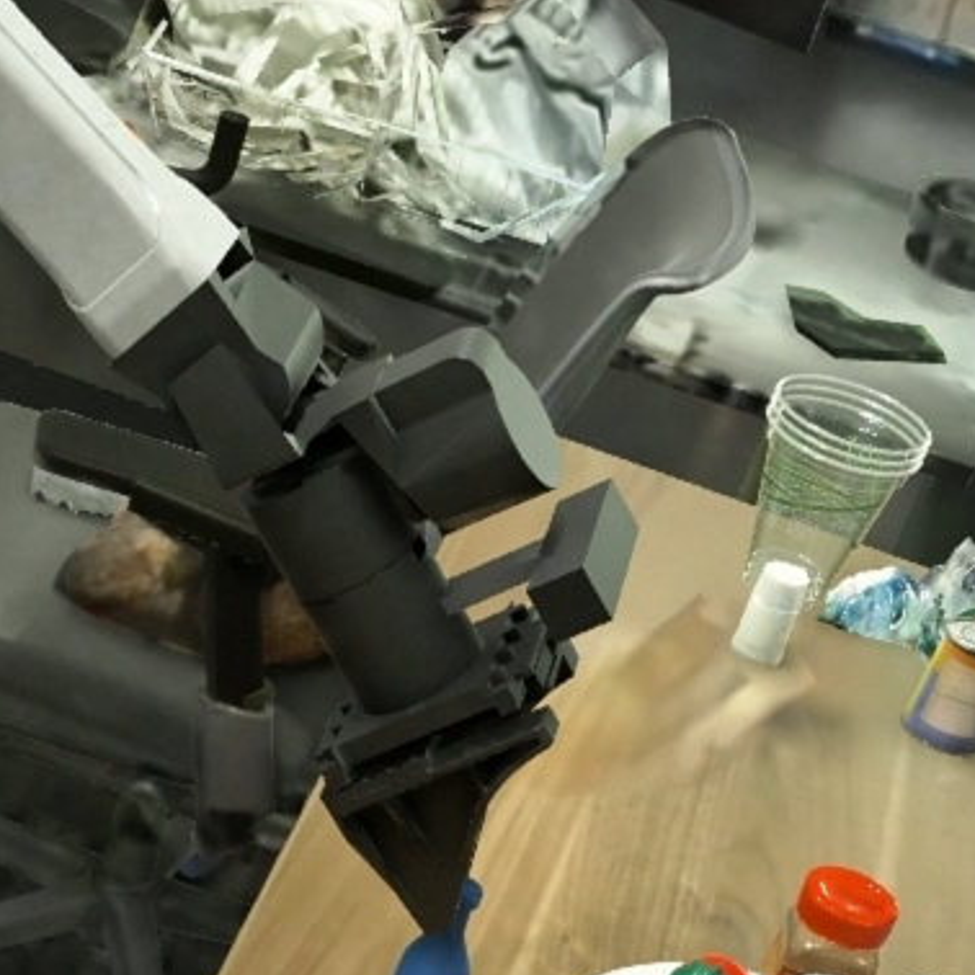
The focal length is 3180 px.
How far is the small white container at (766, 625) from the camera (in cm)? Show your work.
True size ≈ 6.1 cm
Opposite edges: (751, 662), (792, 564)
Apparent size = sqrt((792 - 751)^2 + (662 - 564)^2) = 106 px
Depth = focal length * true size / apparent size = 3180 * 6.1 / 106 = 183.0 cm
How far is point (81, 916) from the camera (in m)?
3.118
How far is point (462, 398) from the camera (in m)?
1.239
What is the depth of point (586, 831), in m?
1.630
